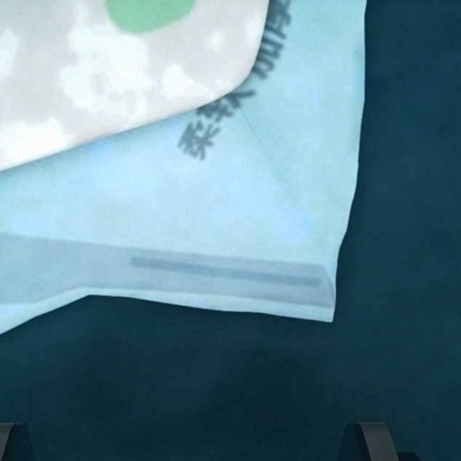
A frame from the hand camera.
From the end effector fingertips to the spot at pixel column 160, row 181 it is 2 in.
